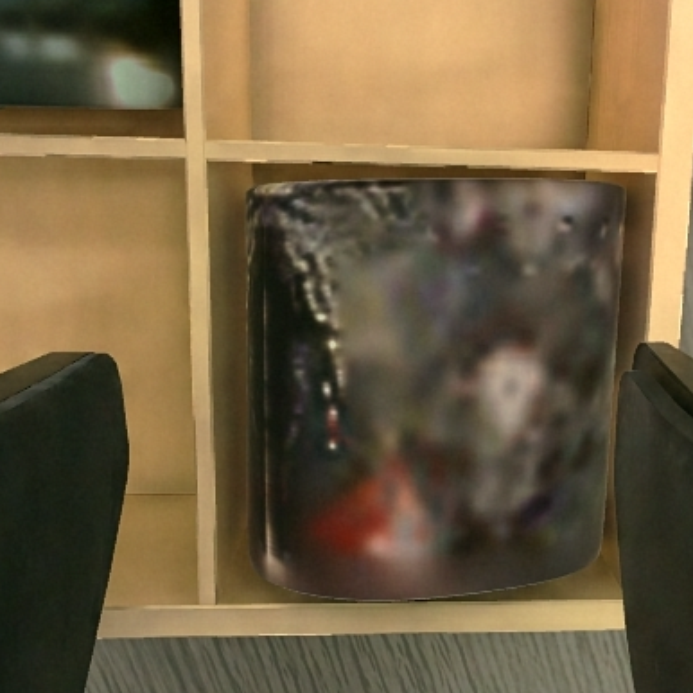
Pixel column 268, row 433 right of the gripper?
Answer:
Nope.
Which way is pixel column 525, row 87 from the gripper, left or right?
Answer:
Right.
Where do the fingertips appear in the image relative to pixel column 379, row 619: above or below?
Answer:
Above.
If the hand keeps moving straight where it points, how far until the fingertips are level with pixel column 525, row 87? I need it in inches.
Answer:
4.3 inches.
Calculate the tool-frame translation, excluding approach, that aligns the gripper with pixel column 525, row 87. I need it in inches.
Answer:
Right: 0.9 inches / up: 1.9 inches.
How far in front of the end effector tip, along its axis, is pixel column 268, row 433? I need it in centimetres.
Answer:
5.6 centimetres.
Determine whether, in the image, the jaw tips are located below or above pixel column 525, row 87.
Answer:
Below.
